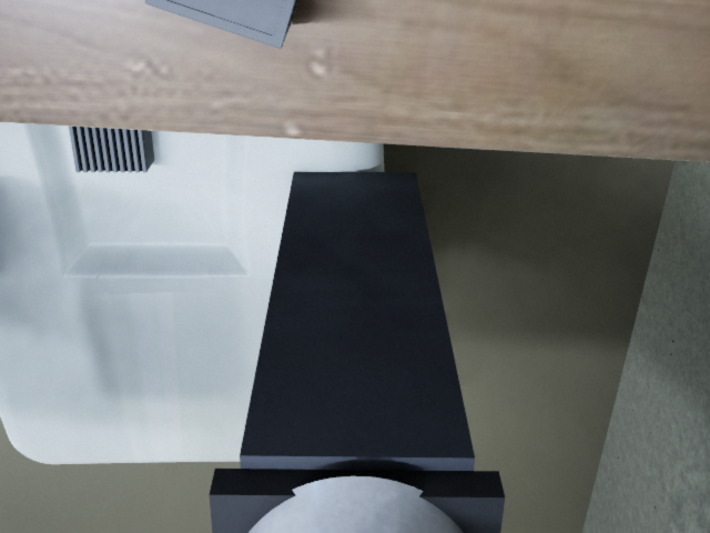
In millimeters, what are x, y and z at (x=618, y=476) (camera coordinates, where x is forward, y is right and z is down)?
(1464, 480, 383)

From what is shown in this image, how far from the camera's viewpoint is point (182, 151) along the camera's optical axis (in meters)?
0.94

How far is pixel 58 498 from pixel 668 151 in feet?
4.98

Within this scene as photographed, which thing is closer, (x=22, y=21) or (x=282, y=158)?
(x=22, y=21)

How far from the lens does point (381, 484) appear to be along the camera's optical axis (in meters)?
0.46

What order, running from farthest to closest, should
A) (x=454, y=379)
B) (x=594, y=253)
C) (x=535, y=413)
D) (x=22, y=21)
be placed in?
(x=535, y=413) > (x=594, y=253) > (x=454, y=379) > (x=22, y=21)

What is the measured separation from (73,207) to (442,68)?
2.301 ft

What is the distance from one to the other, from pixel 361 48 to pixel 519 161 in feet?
3.16

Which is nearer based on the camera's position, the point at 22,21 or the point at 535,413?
the point at 22,21

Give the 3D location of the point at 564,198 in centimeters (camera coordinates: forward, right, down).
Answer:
(132.1, 34.4, -11.2)

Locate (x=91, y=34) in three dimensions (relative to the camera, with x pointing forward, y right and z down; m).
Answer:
(0.365, -0.120, -0.105)

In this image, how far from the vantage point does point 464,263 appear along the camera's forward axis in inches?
54.11

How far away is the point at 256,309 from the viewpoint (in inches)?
39.34

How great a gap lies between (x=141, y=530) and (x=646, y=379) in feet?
3.39

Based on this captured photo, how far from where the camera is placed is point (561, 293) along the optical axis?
1.40 m

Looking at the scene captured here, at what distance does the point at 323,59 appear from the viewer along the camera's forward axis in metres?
0.37

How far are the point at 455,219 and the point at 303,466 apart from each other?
2.957 ft

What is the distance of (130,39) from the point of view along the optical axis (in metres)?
0.37

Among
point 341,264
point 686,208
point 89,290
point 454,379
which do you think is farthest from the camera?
point 686,208

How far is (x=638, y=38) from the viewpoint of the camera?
367 mm

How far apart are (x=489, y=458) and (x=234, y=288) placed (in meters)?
0.79

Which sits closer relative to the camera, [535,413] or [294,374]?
[294,374]

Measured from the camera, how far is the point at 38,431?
1086mm
